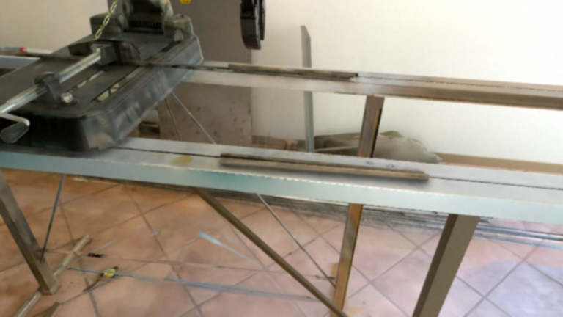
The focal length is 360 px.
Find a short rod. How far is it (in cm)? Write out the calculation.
Location: (234, 161)
Opposite edges: (218, 160), (428, 177)
Span in pixels = √((428 − 218)² + (177 − 160)²) = 211 px
Actual span ≈ 27.5 cm
Distance = focal length × actual span / span in pixels = 360 × 27.5 / 211 = 46.9 cm
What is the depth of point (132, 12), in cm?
78.1
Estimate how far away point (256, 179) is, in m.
0.477
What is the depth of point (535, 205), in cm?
43.5
